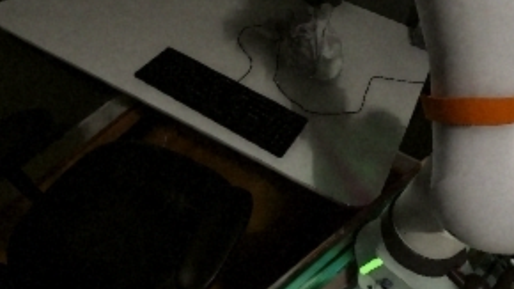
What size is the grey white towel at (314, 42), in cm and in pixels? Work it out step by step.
Actual size: about 21.0 cm
Edges: (271, 48), (341, 39)
Size in the image = sqrt((341 - 271)^2 + (48 - 39)^2) = 71 px
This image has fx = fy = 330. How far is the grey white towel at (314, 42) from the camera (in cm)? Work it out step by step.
Distance from the camera = focal length * actual size / size in the image = 330 * 21.0 / 71 = 97.6 cm
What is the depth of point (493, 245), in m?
0.272
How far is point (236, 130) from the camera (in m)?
0.793
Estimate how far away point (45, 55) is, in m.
1.213
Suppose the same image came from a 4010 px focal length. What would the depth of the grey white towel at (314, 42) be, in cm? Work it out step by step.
Distance from the camera = focal length * actual size / size in the image = 4010 * 21.0 / 71 = 1186.1 cm
